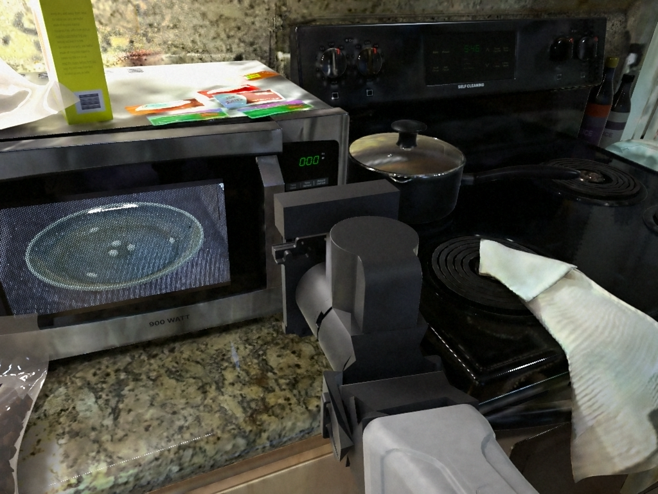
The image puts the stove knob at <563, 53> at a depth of 109.4 cm.
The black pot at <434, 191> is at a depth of 81.2 cm.
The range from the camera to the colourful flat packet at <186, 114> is 59.3 cm.
